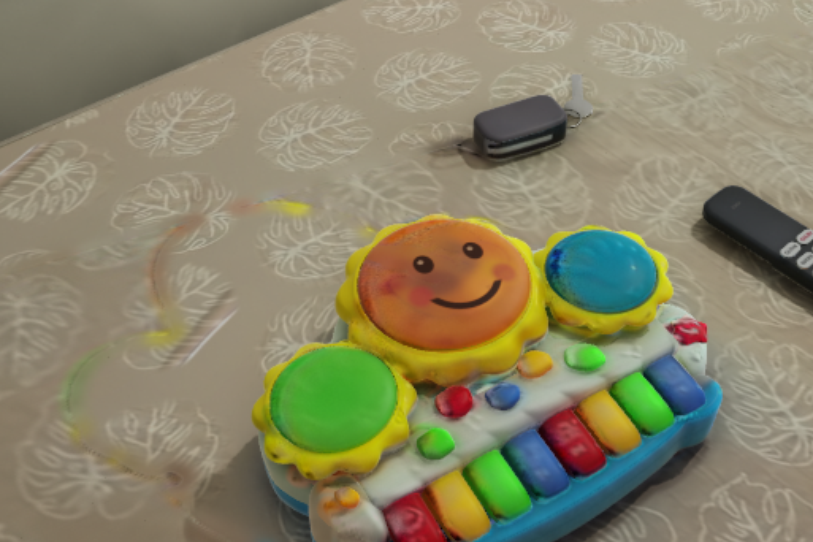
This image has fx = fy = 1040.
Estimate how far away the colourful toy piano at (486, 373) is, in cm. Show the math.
Real span ≈ 23.8 cm
Endpoints: (288, 506), (663, 256)
Span in pixels = √((663 - 288)² + (506 - 256)²) = 451 px
Depth = focal length × real span / span in pixels = 1040 × 23.8 / 451 = 54.9 cm
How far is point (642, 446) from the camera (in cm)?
52.1
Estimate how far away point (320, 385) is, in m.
0.511
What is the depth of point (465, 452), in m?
0.503
